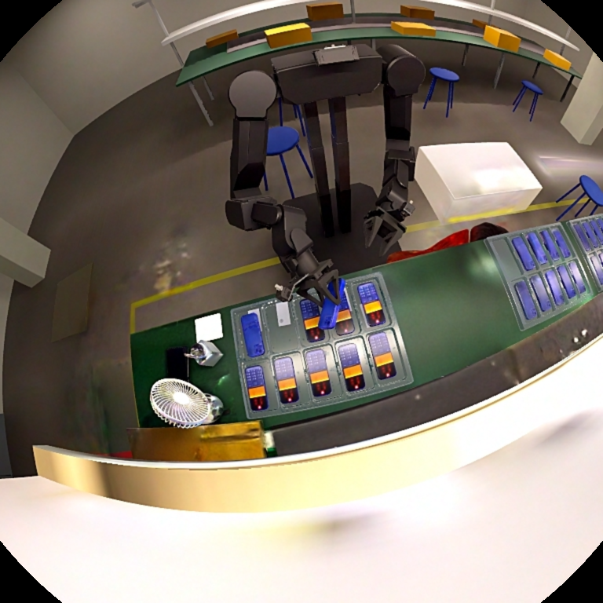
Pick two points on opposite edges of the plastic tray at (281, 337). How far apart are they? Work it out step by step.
True size ~ 47.0 cm
Edges: (237, 367), (398, 327)
Size in pixels = sqrt((398 - 237)**2 + (367 - 327)**2) = 166 px
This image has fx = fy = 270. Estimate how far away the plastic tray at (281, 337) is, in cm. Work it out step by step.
Distance = focal length * true size / size in pixels = 270 * 47.0 / 166 = 76.4 cm
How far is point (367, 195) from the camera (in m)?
1.463
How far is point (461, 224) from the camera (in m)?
1.566
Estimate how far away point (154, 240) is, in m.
1.956
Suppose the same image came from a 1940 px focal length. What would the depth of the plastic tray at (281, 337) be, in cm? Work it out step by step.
Distance = focal length * true size / size in pixels = 1940 * 47.0 / 166 = 549.3 cm
